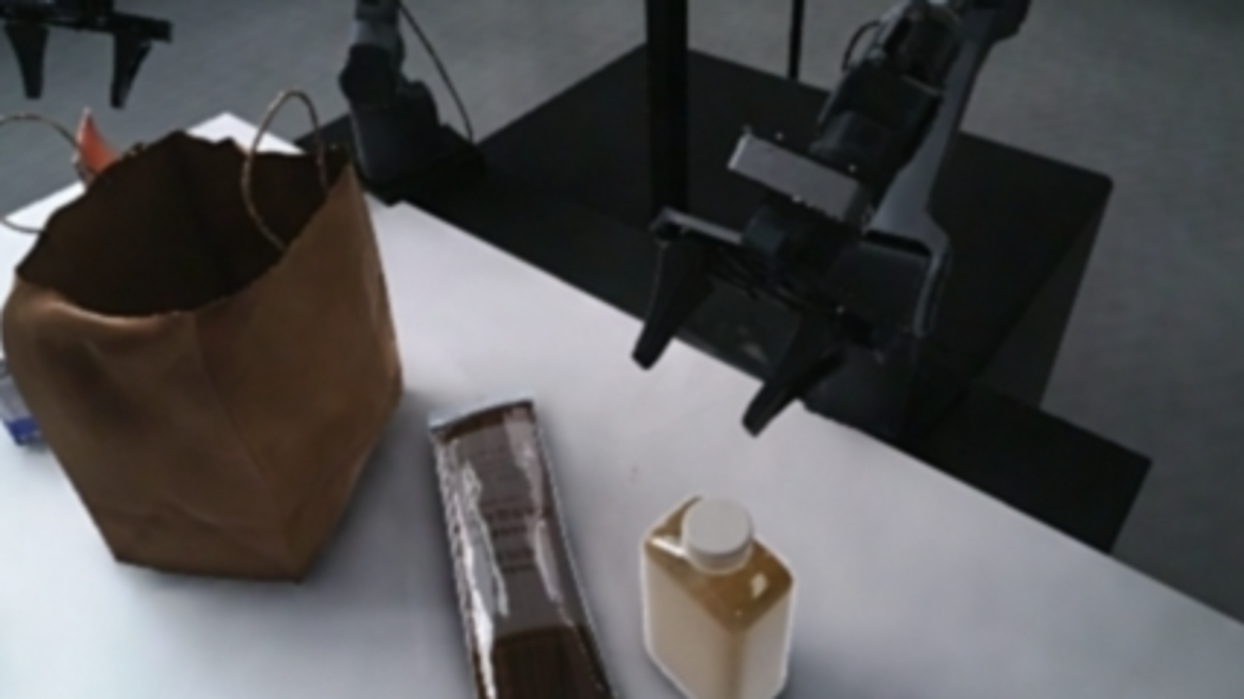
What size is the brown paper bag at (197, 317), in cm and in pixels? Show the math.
Physical size ≈ 34.4 cm
Edge pixels: (140, 143), (284, 582)
Apparent size = √((284 − 140)² + (582 − 143)²) = 462 px
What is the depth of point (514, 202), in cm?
112.0
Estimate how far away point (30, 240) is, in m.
1.064
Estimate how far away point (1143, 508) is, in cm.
157.0
